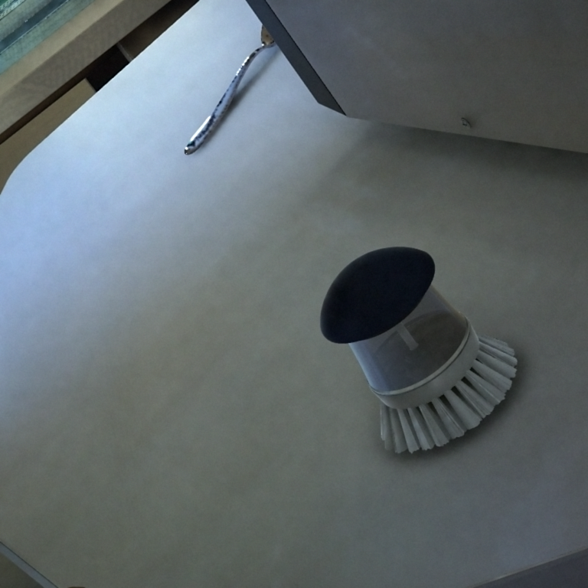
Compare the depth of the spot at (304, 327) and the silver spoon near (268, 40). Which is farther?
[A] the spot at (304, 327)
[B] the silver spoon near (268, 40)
[B] the silver spoon near (268, 40)
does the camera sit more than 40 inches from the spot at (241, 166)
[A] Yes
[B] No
[A] Yes
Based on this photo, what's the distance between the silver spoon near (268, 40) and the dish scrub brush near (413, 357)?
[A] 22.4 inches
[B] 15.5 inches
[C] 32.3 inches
[A] 22.4 inches
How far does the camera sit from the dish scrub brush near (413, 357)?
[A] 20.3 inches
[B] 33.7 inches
[B] 33.7 inches
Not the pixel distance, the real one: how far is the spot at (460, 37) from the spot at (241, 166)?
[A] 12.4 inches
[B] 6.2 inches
[A] 12.4 inches
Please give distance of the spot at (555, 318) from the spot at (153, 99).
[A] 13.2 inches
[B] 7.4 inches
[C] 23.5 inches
[C] 23.5 inches
